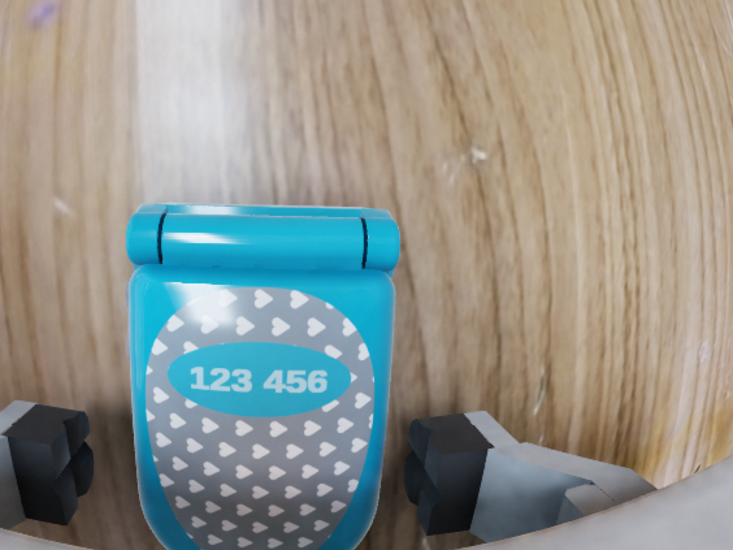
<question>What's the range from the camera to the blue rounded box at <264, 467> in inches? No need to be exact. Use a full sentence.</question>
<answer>Along the camera's viewing axis, the blue rounded box at <264, 467> is 3 inches out.</answer>
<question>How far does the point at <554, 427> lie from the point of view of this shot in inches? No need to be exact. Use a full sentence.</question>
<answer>From where the picture was taken, the point at <554, 427> is about 5 inches away.</answer>
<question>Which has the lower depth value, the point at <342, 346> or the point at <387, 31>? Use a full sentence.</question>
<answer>Of the point at <387, 31> and the point at <342, 346>, the one nearer the lens is the point at <342, 346>.</answer>
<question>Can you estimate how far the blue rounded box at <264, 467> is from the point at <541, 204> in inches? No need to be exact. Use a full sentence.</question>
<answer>A string stretched from the point at <541, 204> to the blue rounded box at <264, 467> would measure 3 inches.</answer>
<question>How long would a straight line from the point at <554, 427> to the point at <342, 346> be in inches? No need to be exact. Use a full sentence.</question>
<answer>As the crow flies, the point at <554, 427> to the point at <342, 346> is 3 inches.</answer>
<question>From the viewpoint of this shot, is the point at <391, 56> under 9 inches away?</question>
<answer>Yes</answer>
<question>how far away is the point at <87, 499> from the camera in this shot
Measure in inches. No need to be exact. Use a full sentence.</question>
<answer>The estimated depth of the point at <87, 499> from the camera is 4 inches.</answer>
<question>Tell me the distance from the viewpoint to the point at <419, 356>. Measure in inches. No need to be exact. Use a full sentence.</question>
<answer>The z-distance from the camera to the point at <419, 356> is 4 inches.</answer>
